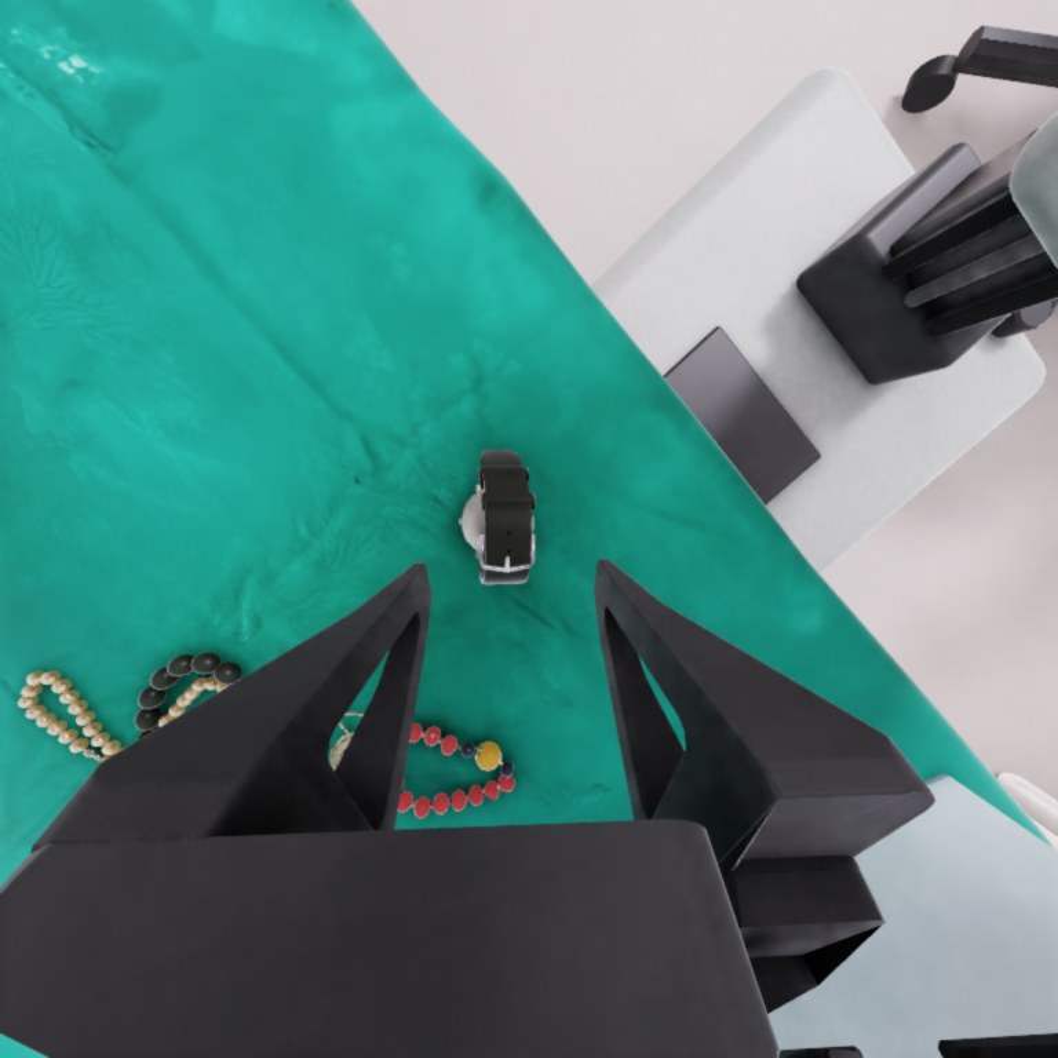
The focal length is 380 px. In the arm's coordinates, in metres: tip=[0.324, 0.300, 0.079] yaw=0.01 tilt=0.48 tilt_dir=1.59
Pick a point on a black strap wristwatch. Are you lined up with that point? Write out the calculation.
Black strap wristwatch: pixel (510, 517)
Where the gripper would land: (513, 558)
Gap right in the image ~ -0.001 m
Gap up in the image ~ 0.016 m
Image right, in the arm's axes = (cos(yaw), sin(yaw)) = (cos(0.01), sin(0.01)) = (1.000, 0.010)
Image up, in the arm's axes = (-sin(yaw), cos(yaw)) = (-0.010, 1.000)
Move = gap right * image right + gap up * image up = -0.001 * (1.000, 0.010) + 0.016 * (-0.010, 1.000) = (-0.001, 0.016) m
New position = tip + move = (0.324, 0.300) + (-0.001, 0.016) = (0.323, 0.316) m
Distance to move = sqrt((-0.001)**2 + 0.016**2) = 0.016 m
Lined up (within 0.02 m)? 0.016 < 0.02, so yes
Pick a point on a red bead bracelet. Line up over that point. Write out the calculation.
Red bead bracelet: pixel (491, 756)
Where the gripper would land: (513, 558)
Gap right in the image ~ -0.016 m
Gap up in the image ~ -0.127 m
Image right, in the arm's axes = (cos(yaw), sin(yaw)) = (cos(0.01), sin(0.01)) = (1.000, 0.010)
Image up, in the arm's axes = (-sin(yaw), cos(yaw)) = (-0.010, 1.000)
Move = gap right * image right + gap up * image up = -0.016 * (1.000, 0.010) + (-0.127) * (-0.010, 1.000) = (-0.015, -0.127) m
New position = tip + move = (0.324, 0.300) + (-0.015, -0.127) = (0.309, 0.173) m
Distance to move = sqrt((-0.015)**2 + (-0.127)**2) = 0.128 m
Already lined up (within 0.02 m)? 0.128 >= 0.02, so no
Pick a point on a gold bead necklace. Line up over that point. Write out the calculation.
Gold bead necklace: pixel (43, 719)
Where the gripper would land: (513, 558)
Gap right in the image ~ -0.267 m
Gap up in the image ~ -0.100 m
Image right, in the arm's axes = (cos(yaw), sin(yaw)) = (cos(0.01), sin(0.01)) = (1.000, 0.010)
Image up, in the arm's axes = (-sin(yaw), cos(yaw)) = (-0.010, 1.000)
Move = gap right * image right + gap up * image up = -0.267 * (1.000, 0.010) + (-0.100) * (-0.010, 1.000) = (-0.266, -0.103) m
New position = tip + move = (0.324, 0.300) + (-0.266, -0.103) = (0.058, 0.197) m
Distance to move = sqrt((-0.266)**2 + (-0.103)**2) = 0.285 m
Already lined up (within 0.02 m)? 0.285 >= 0.02, so no
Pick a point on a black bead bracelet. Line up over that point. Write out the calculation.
Black bead bracelet: pixel (159, 686)
Where the gripper would land: (513, 558)
Gap right in the image ~ -0.196 m
Gap up in the image ~ -0.080 m
Image right, in the arm's axes = (cos(yaw), sin(yaw)) = (cos(0.01), sin(0.01)) = (1.000, 0.010)
Image up, in the arm's axes = (-sin(yaw), cos(yaw)) = (-0.010, 1.000)
Move = gap right * image right + gap up * image up = -0.196 * (1.000, 0.010) + (-0.080) * (-0.010, 1.000) = (-0.195, -0.082) m
New position = tip + move = (0.324, 0.300) + (-0.195, -0.082) = (0.129, 0.218) m
Distance to move = sqrt((-0.195)**2 + (-0.082)**2) = 0.212 m
Already lined up (within 0.02 m)? 0.212 >= 0.02, so no
